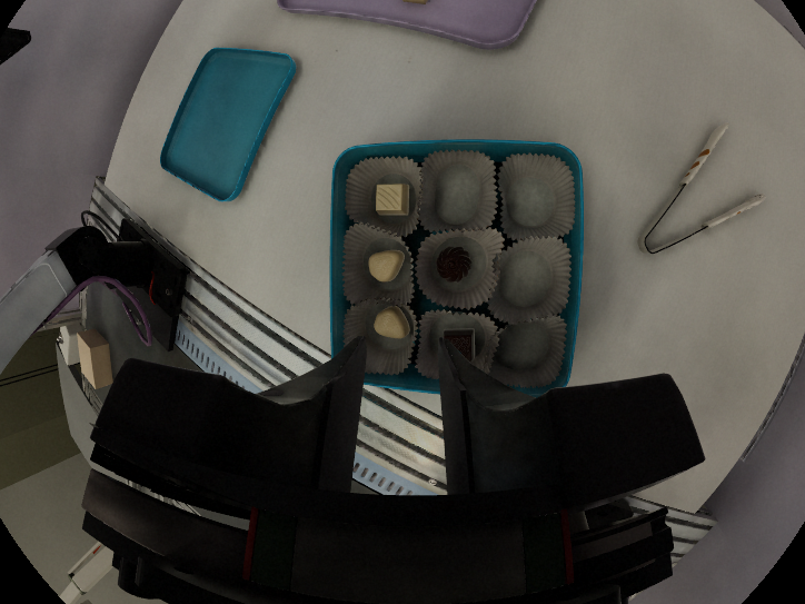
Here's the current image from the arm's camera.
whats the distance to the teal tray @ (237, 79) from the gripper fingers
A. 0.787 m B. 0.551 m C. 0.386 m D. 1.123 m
C.
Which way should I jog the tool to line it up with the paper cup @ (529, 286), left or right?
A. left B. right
B.
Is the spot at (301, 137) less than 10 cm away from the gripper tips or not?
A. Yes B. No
B.
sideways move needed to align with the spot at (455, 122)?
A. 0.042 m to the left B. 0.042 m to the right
B.
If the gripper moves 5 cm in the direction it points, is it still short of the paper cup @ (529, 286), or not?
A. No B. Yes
B.
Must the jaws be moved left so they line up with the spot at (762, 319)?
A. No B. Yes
A.
